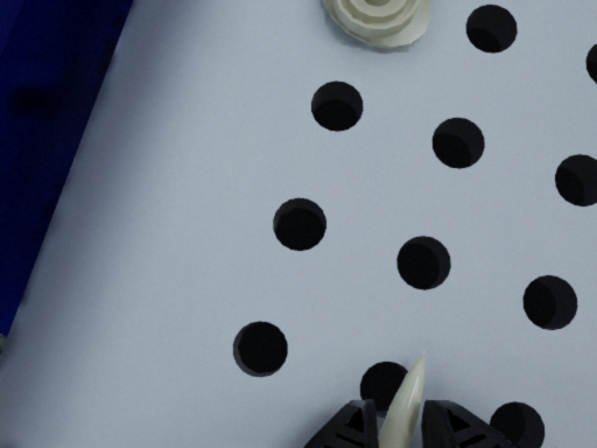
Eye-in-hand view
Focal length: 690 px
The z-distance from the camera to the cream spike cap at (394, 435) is 4.5 inches.
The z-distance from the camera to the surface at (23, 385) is 5.0 inches.
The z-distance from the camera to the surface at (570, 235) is 5.1 inches.
